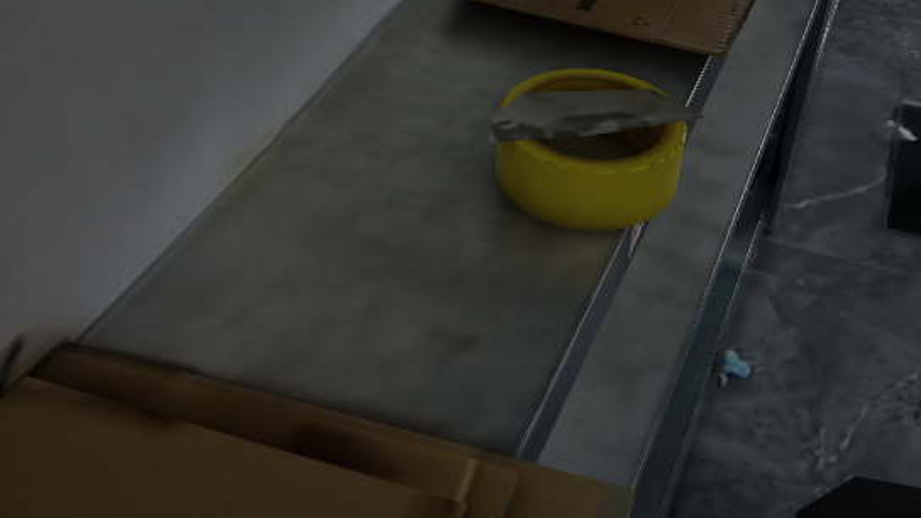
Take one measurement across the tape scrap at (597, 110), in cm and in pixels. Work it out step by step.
True span ≈ 10.0 cm
Opposite edges: (492, 119), (680, 104)
Span in pixels = √((680 − 492)² + (119 − 104)²) = 189 px
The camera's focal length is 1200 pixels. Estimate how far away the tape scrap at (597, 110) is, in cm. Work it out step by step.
Distance = focal length × true span ÷ span in pixels = 1200 × 10.0 ÷ 189 = 63.5 cm
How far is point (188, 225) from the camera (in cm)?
57.7
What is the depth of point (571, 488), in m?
0.466
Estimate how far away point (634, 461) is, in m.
1.013
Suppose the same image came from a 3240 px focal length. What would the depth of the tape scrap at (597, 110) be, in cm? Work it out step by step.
Distance = focal length × true span ÷ span in pixels = 3240 × 10.0 ÷ 189 = 171.4 cm
